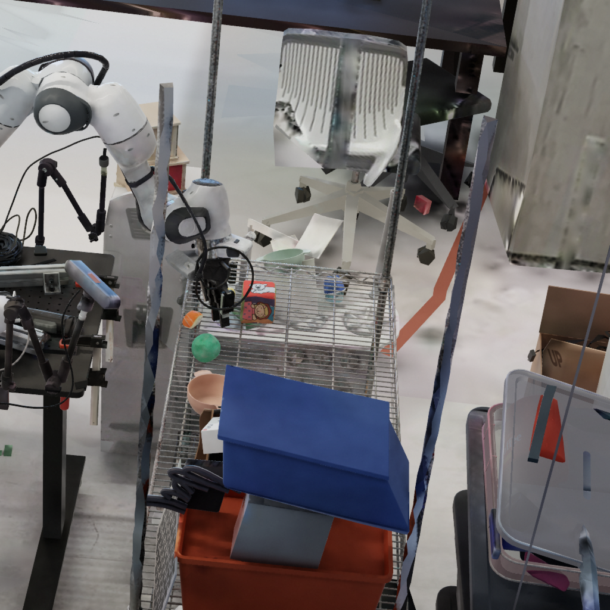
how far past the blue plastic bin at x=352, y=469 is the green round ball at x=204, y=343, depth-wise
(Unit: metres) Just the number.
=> 0.98
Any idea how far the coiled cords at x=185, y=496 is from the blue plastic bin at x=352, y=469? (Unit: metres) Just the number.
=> 0.37
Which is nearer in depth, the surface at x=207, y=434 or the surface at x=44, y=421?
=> surface at x=207, y=434
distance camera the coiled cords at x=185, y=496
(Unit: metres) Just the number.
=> 2.71
